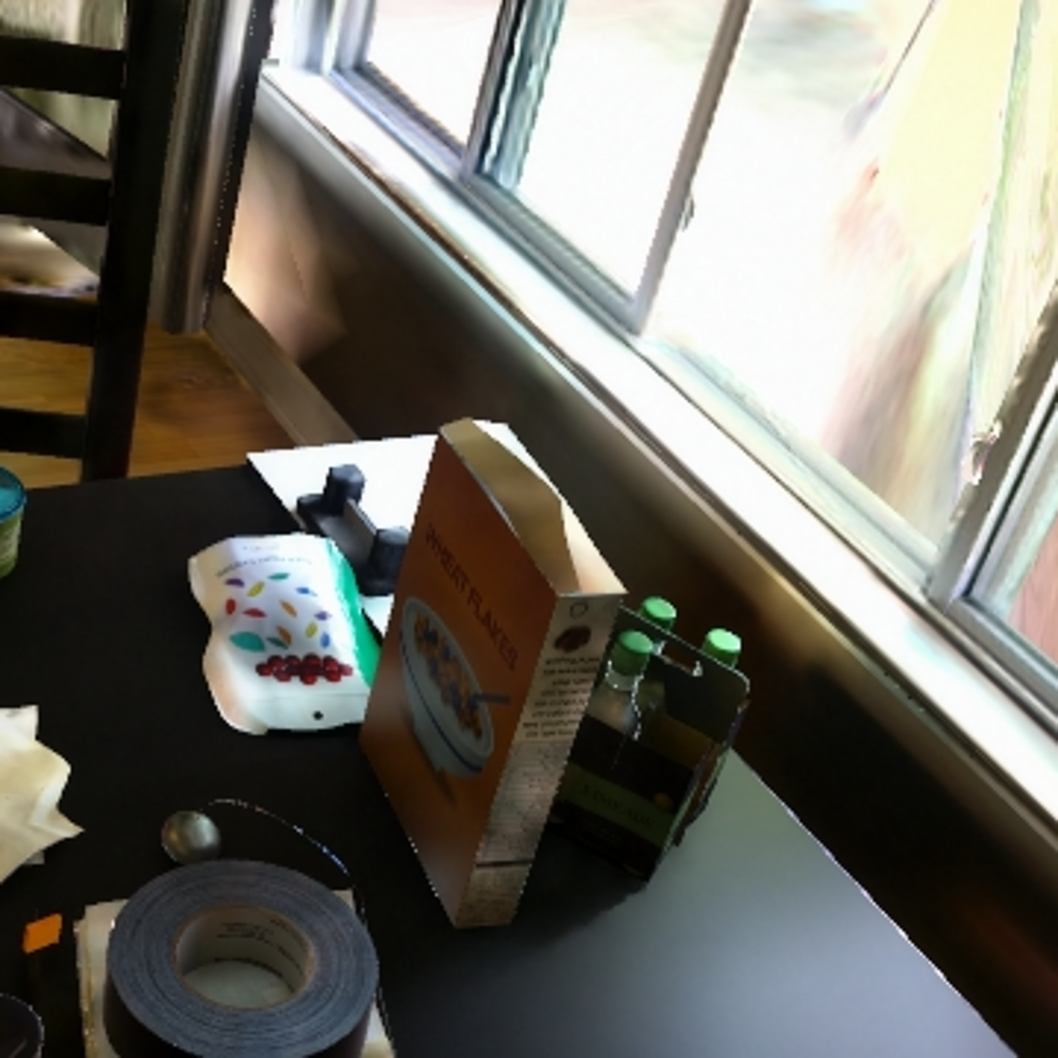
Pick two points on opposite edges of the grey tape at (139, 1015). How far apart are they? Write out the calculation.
True size: about 15.4 cm
Edges: (105, 959), (375, 959)
Apparent size = 375 - 105 = 270 px
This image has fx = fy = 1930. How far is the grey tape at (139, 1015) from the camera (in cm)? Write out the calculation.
Depth = focal length * true size / apparent size = 1930 * 15.4 / 270 = 110.1 cm
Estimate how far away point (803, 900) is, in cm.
140.9
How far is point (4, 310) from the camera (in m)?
1.981
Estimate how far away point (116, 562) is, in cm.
159.2
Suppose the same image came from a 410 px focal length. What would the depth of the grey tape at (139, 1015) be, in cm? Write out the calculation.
Depth = focal length * true size / apparent size = 410 * 15.4 / 270 = 23.4 cm
